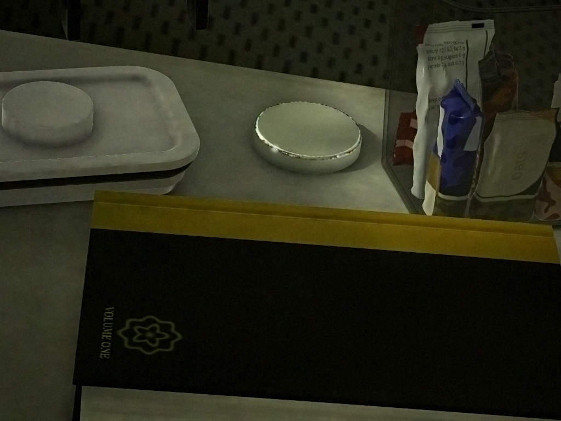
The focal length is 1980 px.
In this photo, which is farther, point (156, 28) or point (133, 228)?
point (156, 28)

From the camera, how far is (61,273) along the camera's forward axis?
1046mm

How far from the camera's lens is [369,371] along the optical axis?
92.5 centimetres

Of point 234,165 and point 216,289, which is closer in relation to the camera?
point 216,289

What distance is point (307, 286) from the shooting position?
97.7 centimetres

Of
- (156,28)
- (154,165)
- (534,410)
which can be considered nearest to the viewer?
(534,410)

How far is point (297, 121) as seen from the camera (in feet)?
3.863

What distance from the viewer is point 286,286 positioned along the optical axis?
3.197 feet

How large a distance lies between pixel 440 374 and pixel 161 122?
0.275m

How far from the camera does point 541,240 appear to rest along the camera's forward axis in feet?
3.390

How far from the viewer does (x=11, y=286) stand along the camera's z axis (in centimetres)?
103.1

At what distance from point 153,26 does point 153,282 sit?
1.390 feet

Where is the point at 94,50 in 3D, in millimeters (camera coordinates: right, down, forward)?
(-117, -101, 1246)

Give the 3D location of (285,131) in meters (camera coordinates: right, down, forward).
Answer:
(0.003, -0.046, 1.166)

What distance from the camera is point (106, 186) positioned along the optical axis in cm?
109.3

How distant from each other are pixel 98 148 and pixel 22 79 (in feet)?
0.262

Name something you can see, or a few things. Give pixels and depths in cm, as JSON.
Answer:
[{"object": "round disc", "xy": [289, 139], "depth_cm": 116.0}]

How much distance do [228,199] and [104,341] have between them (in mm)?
215
